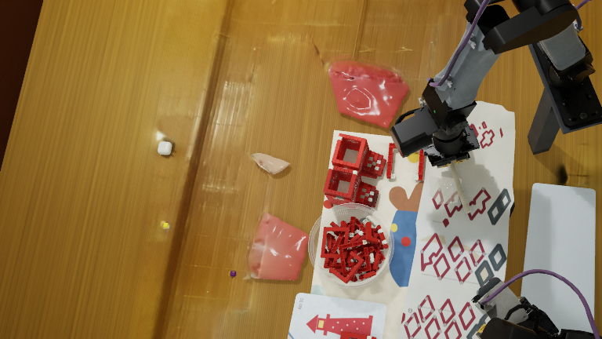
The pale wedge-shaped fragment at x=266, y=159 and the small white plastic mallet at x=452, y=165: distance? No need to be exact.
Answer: 2 feet
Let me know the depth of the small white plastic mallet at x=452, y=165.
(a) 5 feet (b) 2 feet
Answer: (a) 5 feet
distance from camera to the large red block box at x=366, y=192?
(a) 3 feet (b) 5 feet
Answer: (b) 5 feet
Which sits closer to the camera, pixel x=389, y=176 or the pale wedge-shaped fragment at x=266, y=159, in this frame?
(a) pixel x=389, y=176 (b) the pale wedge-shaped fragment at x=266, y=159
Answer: (a) pixel x=389, y=176
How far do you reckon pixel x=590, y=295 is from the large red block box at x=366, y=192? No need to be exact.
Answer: 2 feet
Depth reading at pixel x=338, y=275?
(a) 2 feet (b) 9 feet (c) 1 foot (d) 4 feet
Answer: (d) 4 feet
